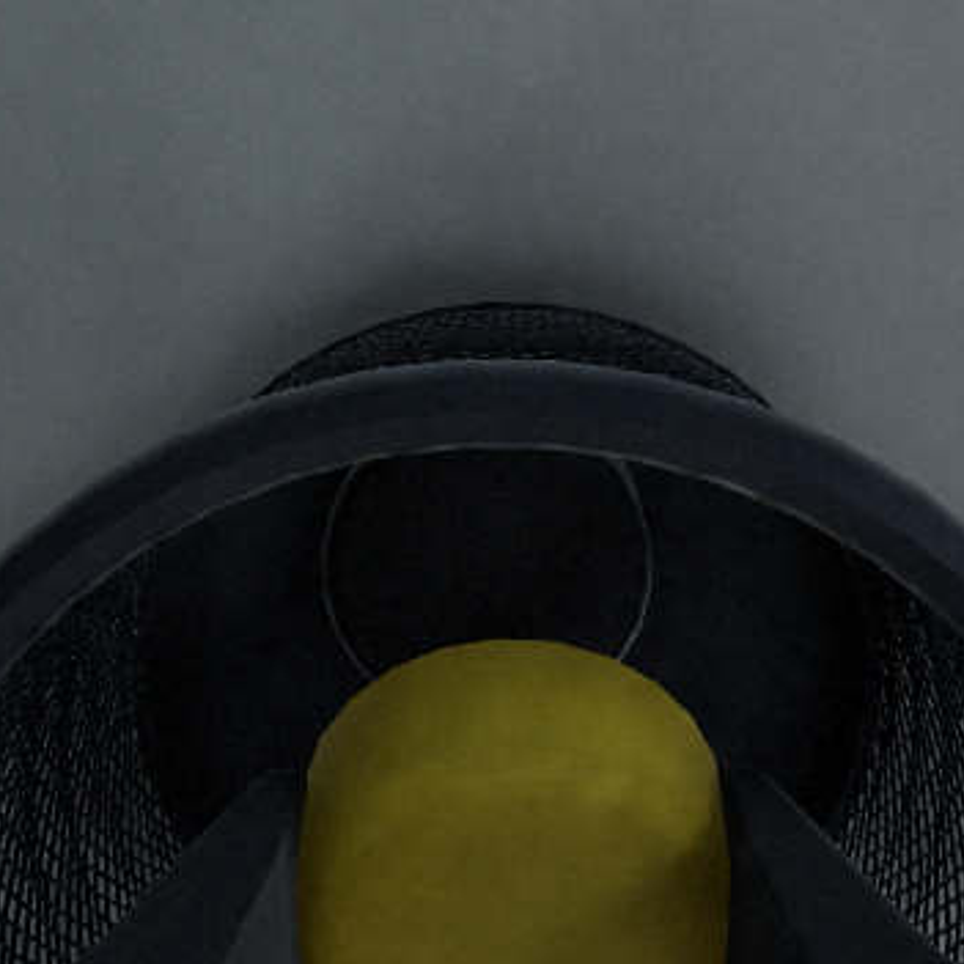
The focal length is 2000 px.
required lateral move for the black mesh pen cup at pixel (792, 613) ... right
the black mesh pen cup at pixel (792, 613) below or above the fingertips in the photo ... above
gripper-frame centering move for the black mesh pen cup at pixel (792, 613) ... 0.03 m to the right, then 0.03 m down
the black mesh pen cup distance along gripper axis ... 0.08 m
